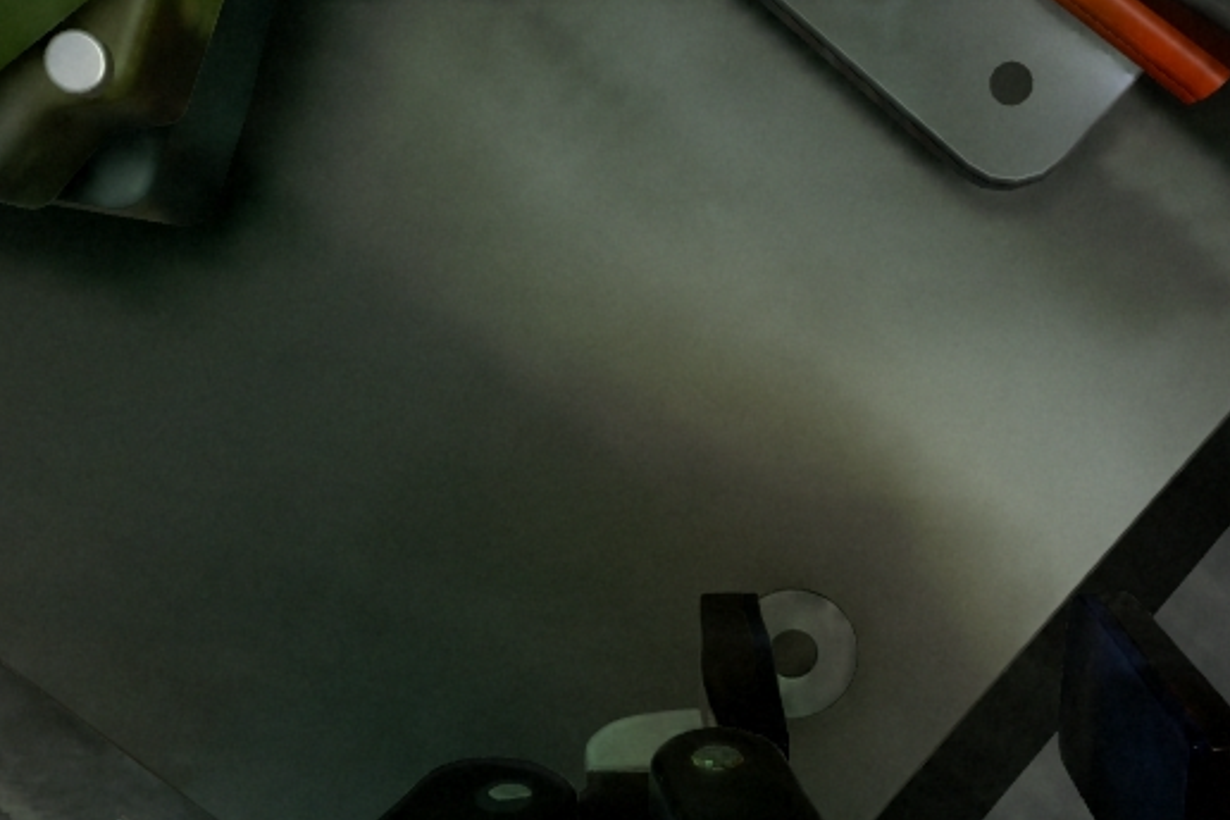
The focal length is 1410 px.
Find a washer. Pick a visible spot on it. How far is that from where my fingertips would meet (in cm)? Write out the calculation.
Where the fingertips would meet: at (904, 664), depth: about 16.9 cm
Washer: at (835, 640), depth: about 20.9 cm
Forward = object depth - fingertip depth = 20.9 - 16.9 = 4.0 cm
Right of the fingertips: about -0.3 cm
Down from the fingertips: about 0.2 cm
Straight-line distance = sqrt(forward^2 + right^2 + down^2) = sqrt(4.0^2 + (-0.3)^2 + 0.2^2) = 4.0 cm
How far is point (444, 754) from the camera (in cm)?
21.4
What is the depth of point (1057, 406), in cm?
20.8
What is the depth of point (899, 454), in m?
0.21
